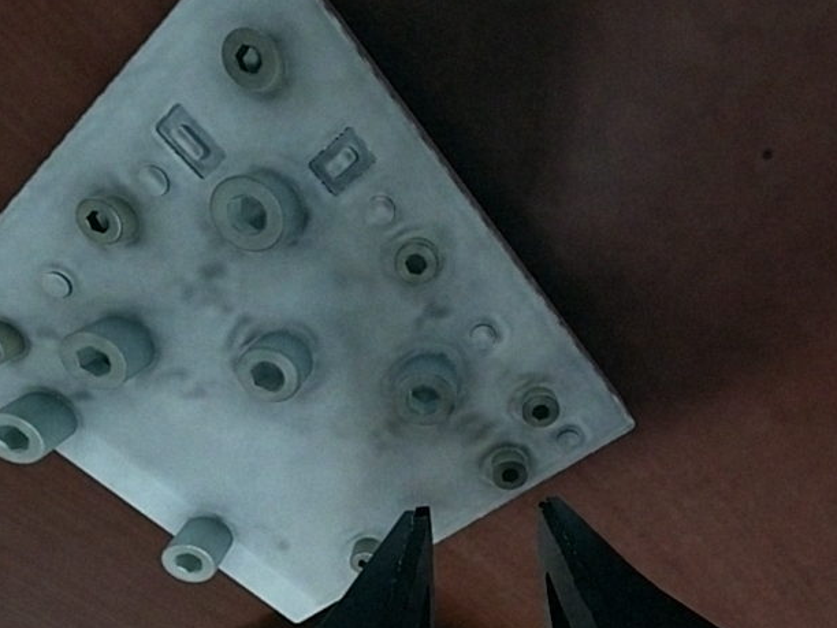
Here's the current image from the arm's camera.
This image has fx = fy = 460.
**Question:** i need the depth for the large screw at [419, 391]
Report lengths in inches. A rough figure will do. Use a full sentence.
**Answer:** Along the camera's viewing axis, the large screw at [419, 391] is 4 inches out.

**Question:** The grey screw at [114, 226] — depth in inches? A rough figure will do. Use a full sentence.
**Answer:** The grey screw at [114, 226] lies at roughly 3 inches from the camera.

